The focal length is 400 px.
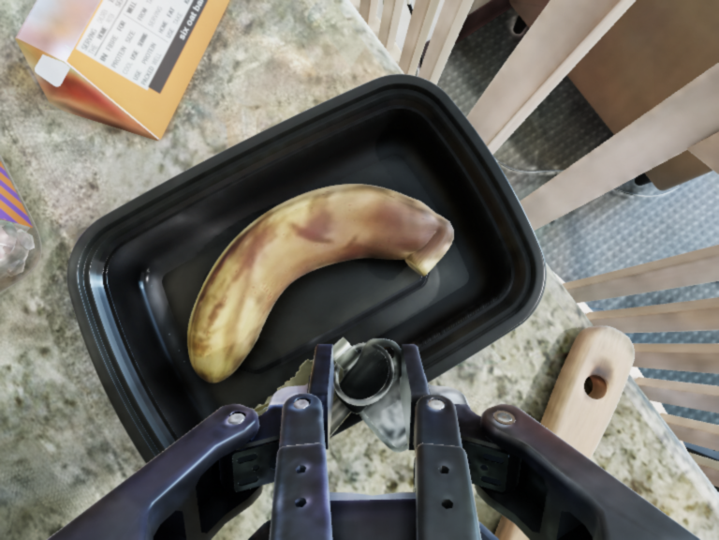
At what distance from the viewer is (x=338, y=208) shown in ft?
0.68

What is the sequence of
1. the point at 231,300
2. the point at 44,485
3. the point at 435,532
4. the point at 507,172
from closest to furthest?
the point at 435,532
the point at 231,300
the point at 44,485
the point at 507,172

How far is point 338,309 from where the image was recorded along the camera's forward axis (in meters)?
0.23

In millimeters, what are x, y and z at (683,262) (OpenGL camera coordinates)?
(251, 6, -309)

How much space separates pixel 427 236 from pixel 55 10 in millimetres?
232

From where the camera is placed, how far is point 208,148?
9.94 inches

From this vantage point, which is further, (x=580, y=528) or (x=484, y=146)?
(x=484, y=146)

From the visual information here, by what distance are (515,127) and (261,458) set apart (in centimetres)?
35.8

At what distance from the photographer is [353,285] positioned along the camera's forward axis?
0.24 metres

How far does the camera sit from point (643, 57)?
973mm

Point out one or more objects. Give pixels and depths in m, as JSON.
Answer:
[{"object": "wooden spoon", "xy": [616, 361], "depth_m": 0.223}, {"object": "banana", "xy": [300, 240], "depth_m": 0.208}, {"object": "wooden chair", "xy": [624, 152], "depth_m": 0.268}]

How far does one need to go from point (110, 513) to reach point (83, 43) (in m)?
0.24

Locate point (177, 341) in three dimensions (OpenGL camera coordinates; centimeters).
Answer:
(-10.7, -4.2, -23.6)

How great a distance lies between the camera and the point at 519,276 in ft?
0.68

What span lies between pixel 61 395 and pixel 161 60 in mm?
208

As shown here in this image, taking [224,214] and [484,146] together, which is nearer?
[484,146]

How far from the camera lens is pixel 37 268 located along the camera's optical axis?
9.53 inches

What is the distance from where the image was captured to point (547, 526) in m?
0.10
